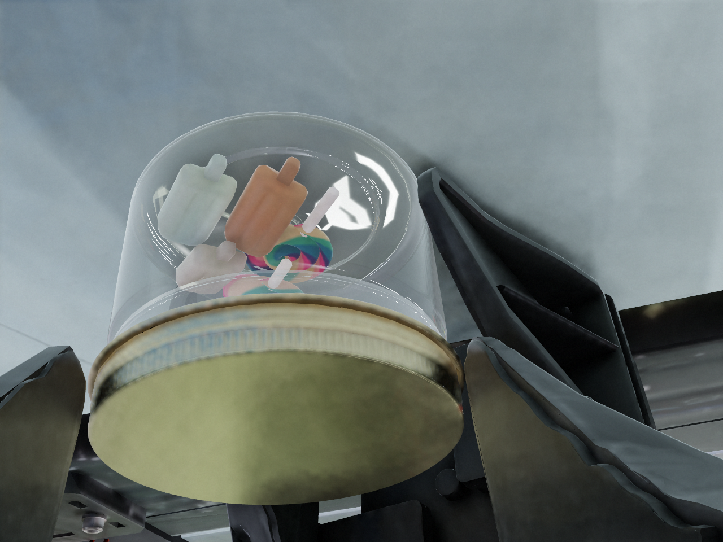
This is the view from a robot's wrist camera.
how far is the spot at pixel (473,297) from the spot at pixel (523,237) in real life
Answer: 37 millimeters
how far is the spot at pixel (669,51) from the spot at pixel (670,421) in real life
Answer: 219 millimeters
how far is the spot at pixel (316,330) from the spot at pixel (148,418) in real life
Answer: 43 millimeters
